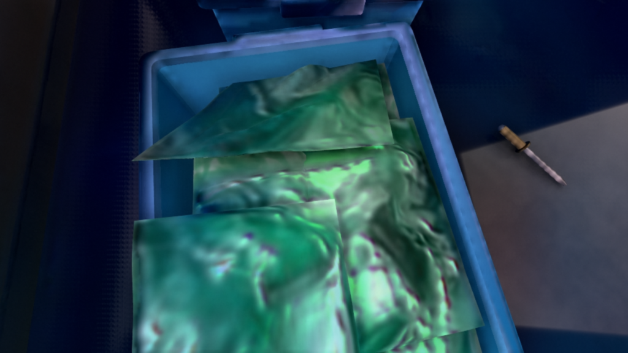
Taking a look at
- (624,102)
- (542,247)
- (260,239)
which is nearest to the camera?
(260,239)

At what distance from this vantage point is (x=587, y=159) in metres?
0.144

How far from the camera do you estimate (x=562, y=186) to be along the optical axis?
139 millimetres

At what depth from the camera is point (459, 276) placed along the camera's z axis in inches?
3.14

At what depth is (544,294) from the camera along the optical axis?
0.408 ft

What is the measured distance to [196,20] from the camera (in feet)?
0.532

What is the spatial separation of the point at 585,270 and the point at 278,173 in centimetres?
14.7

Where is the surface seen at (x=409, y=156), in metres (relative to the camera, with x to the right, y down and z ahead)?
(0.030, -0.006, 0.088)

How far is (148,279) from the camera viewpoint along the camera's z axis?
65 mm

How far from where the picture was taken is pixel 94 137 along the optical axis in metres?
0.140

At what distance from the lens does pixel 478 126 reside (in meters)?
0.147

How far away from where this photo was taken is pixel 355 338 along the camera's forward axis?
0.067 metres

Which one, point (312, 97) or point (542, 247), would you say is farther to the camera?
point (542, 247)

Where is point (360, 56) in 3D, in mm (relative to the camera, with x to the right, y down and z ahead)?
(18, -46, 107)

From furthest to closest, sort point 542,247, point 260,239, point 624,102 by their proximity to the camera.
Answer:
point 624,102, point 542,247, point 260,239

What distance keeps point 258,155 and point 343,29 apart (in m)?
0.054

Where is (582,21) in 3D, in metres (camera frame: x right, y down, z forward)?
(0.161, -0.093, 0.170)

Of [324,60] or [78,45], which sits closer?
[324,60]

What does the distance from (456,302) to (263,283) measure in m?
0.053

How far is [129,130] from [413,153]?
0.134 m

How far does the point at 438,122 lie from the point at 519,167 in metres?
0.083

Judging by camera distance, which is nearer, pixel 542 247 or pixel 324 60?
pixel 324 60

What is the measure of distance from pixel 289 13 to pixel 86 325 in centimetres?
14.9
